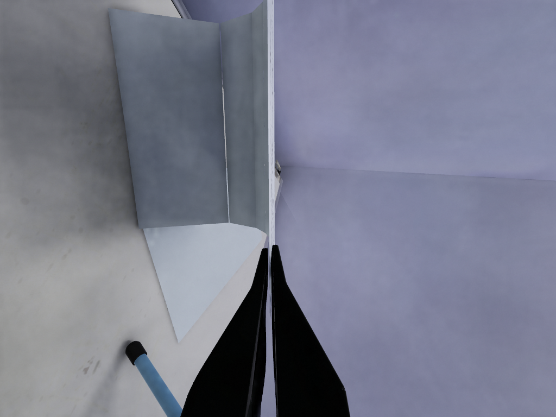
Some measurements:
Q: Measure the spot at pixel (x=372, y=79) to the light blue music stand at (x=149, y=371), straight line. [inches]
A: 19.4 inches or so.
Q: The spot at pixel (x=71, y=114) to the spot at pixel (x=236, y=121), how far in inches?
A: My estimate is 5.6 inches.
Q: Please determine how far apart the spot at pixel (x=290, y=381) and the spot at pixel (x=251, y=391) are. [inches]
A: It's about 0.5 inches.
Q: How far off is the spot at pixel (x=71, y=114) from whoever took this picture in inches?
A: Roughly 8.2 inches from the viewpoint.
Q: What depth does the camera see the light blue music stand at (x=149, y=371) at in inches?
A: 10.1 inches, roughly.
Q: how far away is the spot at pixel (x=290, y=381) from the camera in this shot
[inches]
A: Roughly 3.2 inches from the viewpoint.
